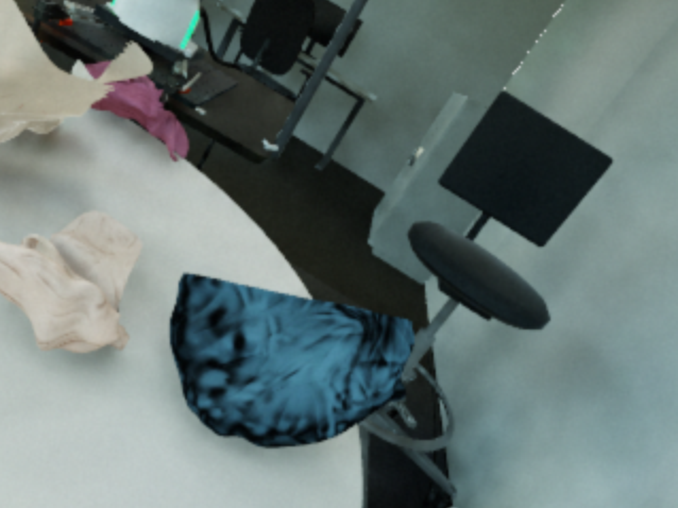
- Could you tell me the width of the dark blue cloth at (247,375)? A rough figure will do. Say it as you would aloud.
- Four inches
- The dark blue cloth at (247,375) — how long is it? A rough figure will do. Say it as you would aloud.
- Seven inches
